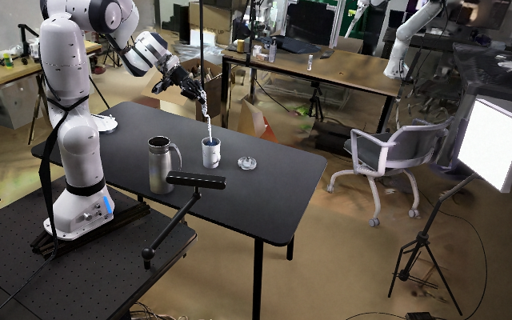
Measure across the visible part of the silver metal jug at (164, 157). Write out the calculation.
Physical size ~ 24.1 cm
Edges: (164, 136), (166, 194)
Size in pixels = sqrt((166 - 164)**2 + (194 - 136)**2) = 58 px
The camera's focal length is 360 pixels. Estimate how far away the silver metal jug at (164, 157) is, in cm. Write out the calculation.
Depth = focal length * physical size / size in pixels = 360 * 24.1 / 58 = 149.6 cm
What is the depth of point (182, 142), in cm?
184.4
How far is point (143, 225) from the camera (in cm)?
126.8
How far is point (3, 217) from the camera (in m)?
1.247
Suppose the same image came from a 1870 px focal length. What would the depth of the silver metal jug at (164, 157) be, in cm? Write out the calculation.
Depth = focal length * physical size / size in pixels = 1870 * 24.1 / 58 = 777.0 cm
